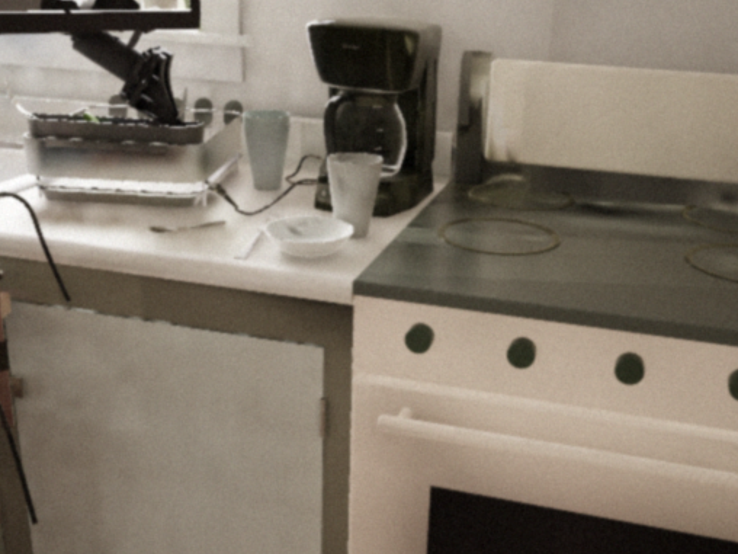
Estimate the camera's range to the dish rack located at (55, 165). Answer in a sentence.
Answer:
Along the camera's viewing axis, the dish rack located at (55, 165) is 1.53 m out.
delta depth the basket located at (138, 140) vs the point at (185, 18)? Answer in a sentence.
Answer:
From the camera, the basket located at (138, 140) is more distant than the point at (185, 18) by 0.48 m.
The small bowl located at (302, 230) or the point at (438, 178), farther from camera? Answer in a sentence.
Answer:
Comparing the small bowl located at (302, 230) with the point at (438, 178), the object at greater depth is the point at (438, 178).
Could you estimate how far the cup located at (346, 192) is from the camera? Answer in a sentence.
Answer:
The camera sees the cup located at (346, 192) at a depth of 1.39 m.
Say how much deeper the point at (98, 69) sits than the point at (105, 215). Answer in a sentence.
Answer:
The depth gap between the point at (105, 215) and the farther point at (98, 69) is 0.45 m.
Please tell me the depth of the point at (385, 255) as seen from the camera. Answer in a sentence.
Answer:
The point at (385, 255) appears at a camera distance of 1.33 m.
